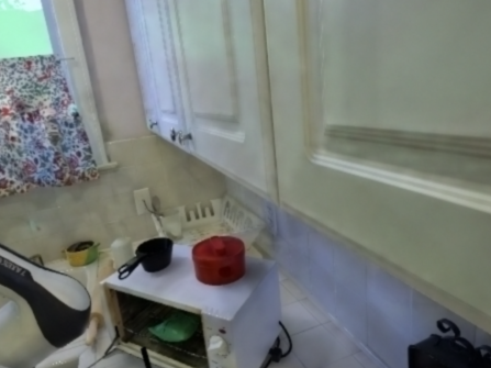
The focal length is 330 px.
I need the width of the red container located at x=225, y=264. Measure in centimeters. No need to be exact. 11 centimetres.
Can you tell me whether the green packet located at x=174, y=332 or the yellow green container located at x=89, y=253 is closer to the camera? The green packet.
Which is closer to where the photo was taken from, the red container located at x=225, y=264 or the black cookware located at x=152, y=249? The red container.
